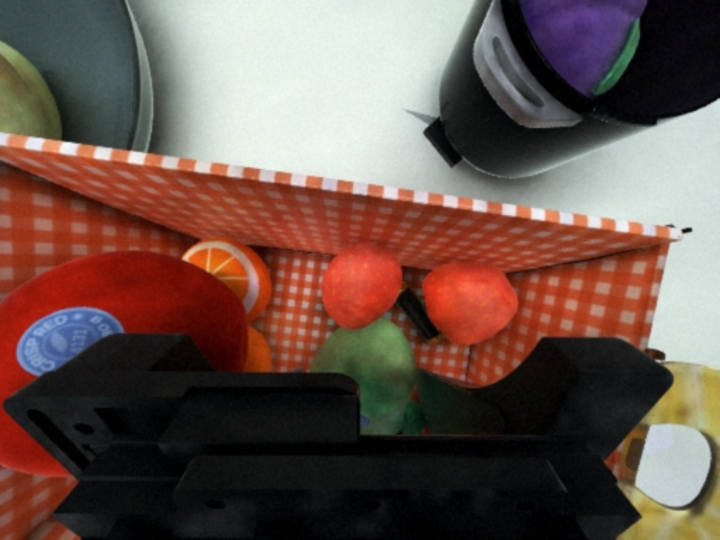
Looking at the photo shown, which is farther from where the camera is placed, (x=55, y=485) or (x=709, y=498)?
(x=55, y=485)

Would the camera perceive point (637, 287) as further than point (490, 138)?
No

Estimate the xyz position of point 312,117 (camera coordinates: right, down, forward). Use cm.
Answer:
(-3.5, -11.4, 17.2)

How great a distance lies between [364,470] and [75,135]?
27.3 centimetres

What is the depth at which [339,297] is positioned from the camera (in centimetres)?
12.8

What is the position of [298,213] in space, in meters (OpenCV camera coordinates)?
(-0.027, -0.025, 0.101)

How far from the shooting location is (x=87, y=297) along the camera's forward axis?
0.07m

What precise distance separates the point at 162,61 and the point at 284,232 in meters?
0.17

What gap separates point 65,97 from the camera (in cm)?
16.2

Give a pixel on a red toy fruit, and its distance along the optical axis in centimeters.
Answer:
[366,269], 12.1 centimeters

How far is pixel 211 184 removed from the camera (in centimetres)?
8.4

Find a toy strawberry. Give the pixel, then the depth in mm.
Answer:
(463,308), 130 mm

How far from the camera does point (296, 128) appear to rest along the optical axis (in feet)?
0.56

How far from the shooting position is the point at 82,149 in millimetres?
75

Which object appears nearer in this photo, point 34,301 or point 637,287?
point 34,301

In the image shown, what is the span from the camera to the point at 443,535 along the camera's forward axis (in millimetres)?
34

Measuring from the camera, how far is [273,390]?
40mm

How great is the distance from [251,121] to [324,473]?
0.692 feet

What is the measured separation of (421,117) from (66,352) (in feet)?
0.71
